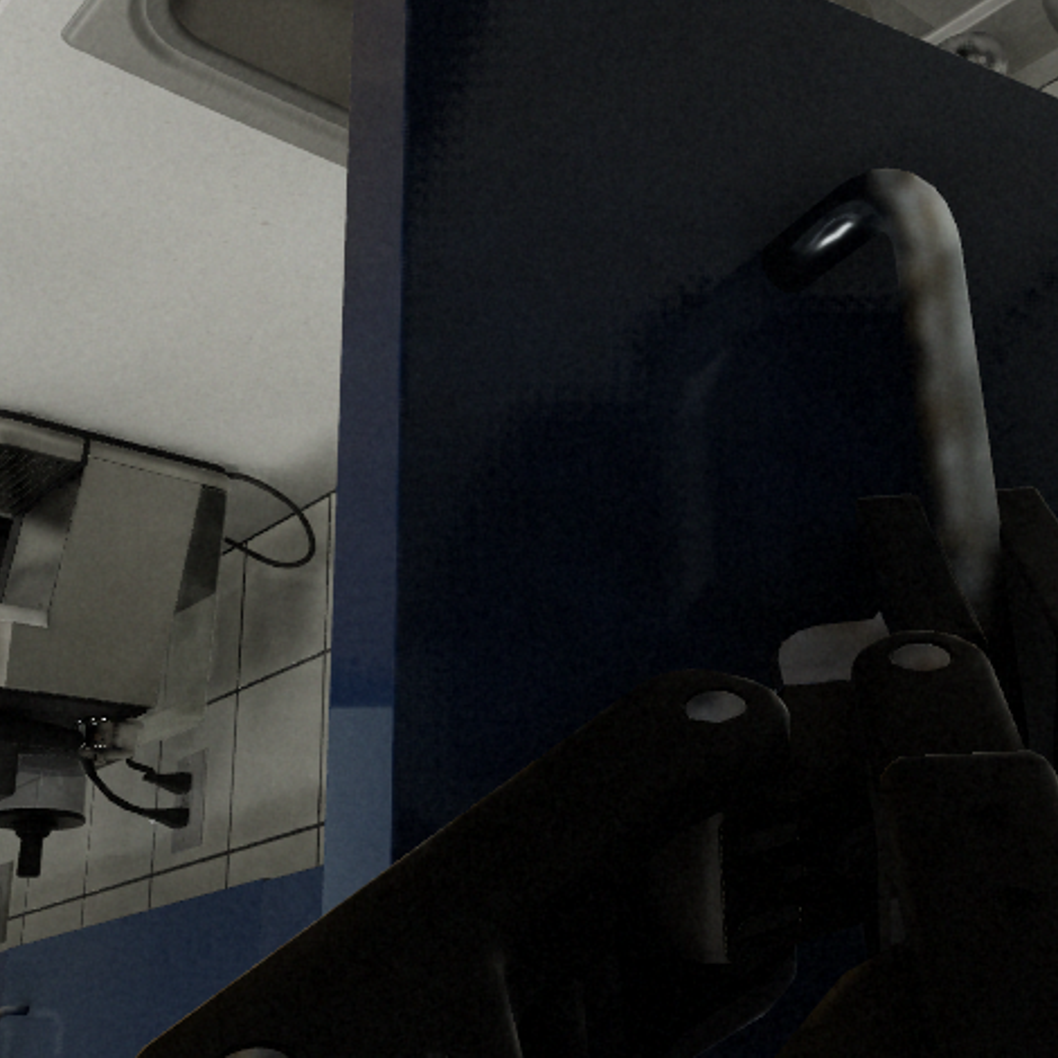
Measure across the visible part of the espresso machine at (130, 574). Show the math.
True size ~ 30.5 cm
Edge pixels: (101, 715), (157, 449)
Apparent size = sqrt((157 - 101)**2 + (715 - 449)**2) = 272 px
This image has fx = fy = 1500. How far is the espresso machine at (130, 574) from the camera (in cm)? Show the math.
Distance = focal length * true size / apparent size = 1500 * 30.5 / 272 = 168.2 cm
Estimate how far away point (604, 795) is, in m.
0.107
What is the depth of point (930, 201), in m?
0.168
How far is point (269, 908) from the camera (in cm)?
99.8
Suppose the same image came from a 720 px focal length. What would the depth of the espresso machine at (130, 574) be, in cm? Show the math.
Distance = focal length * true size / apparent size = 720 * 30.5 / 272 = 80.7 cm
